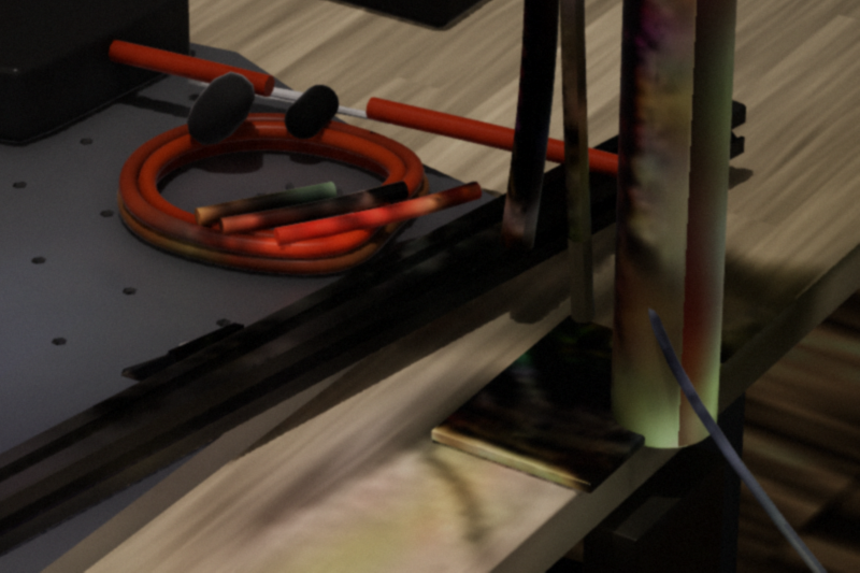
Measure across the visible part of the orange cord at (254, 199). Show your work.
True size ≈ 10.6 cm
Endpoints: (138, 235), (413, 152)
Apparent size = √((413 - 138)² + (235 - 152)²) = 287 px
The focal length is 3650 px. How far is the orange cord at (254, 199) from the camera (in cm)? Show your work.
Distance from the camera = focal length · true size / apparent size = 3650 · 10.6 / 287 = 134.8 cm
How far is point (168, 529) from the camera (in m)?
1.144
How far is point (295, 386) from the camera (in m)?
1.186
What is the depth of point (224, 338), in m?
1.196
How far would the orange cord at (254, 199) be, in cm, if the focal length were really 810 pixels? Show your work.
Distance from the camera = focal length · true size / apparent size = 810 · 10.6 / 287 = 29.9 cm
